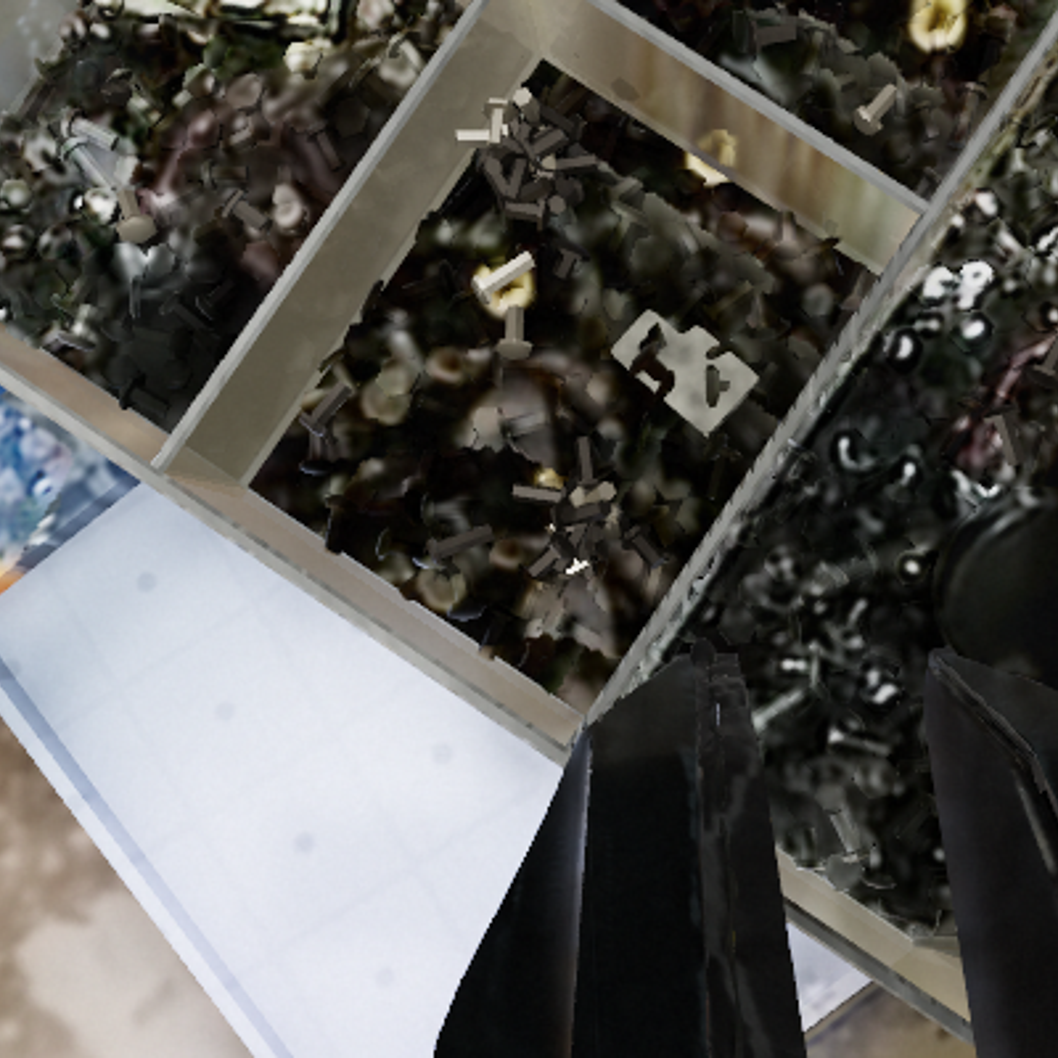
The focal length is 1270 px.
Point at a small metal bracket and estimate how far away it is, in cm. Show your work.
Location: (686, 361)
Edge pixels: (634, 322), (734, 408)
Size in pixels = sqrt((734 - 634)**2 + (408 - 322)**2) = 132 px
Actual size ~ 1.4 cm
Distance from the camera = focal length * actual size / size in pixels = 1270 * 1.4 / 132 = 13.5 cm
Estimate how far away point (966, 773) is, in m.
0.086
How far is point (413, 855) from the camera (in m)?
0.147
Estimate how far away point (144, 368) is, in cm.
14.0
